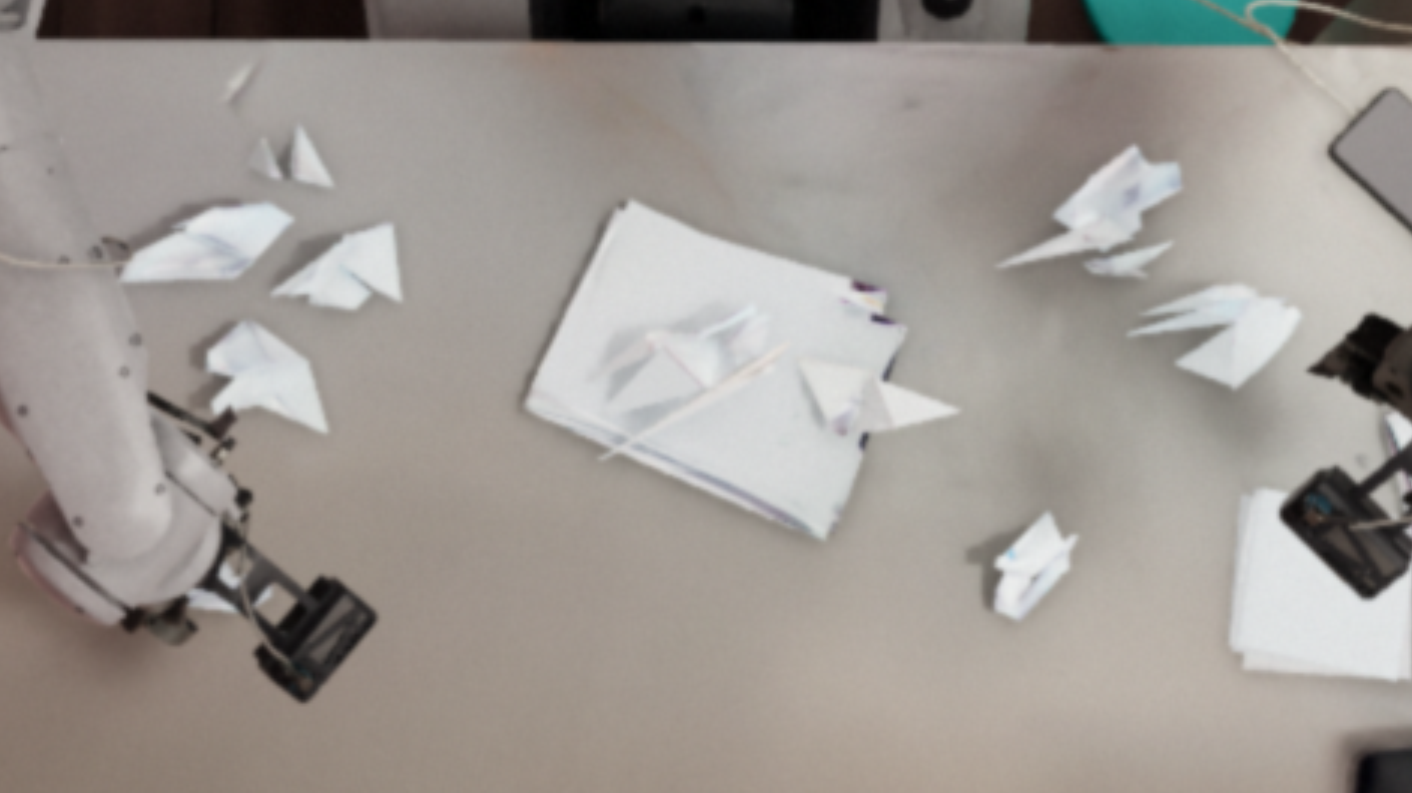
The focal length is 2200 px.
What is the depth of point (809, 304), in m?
1.485
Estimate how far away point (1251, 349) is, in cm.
146.3
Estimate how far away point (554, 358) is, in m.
1.475
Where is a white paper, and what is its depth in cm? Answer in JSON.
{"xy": [698, 361], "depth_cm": 143.2}
